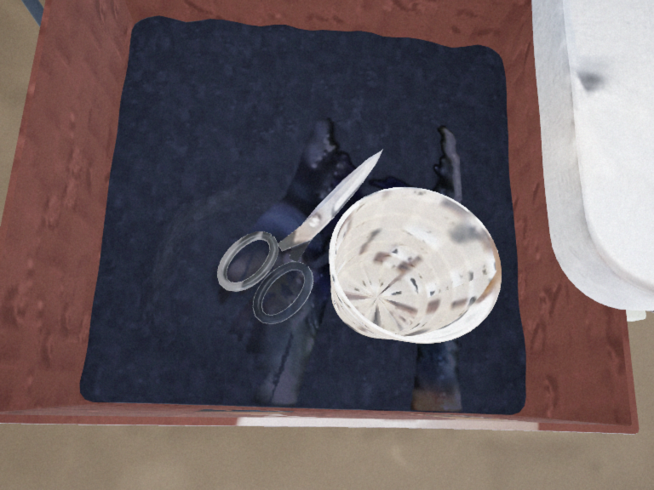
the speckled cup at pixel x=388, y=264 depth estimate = 44.6 cm.
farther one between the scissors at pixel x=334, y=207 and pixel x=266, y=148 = Pixel x=266, y=148.
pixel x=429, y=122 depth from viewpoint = 48.5 cm.
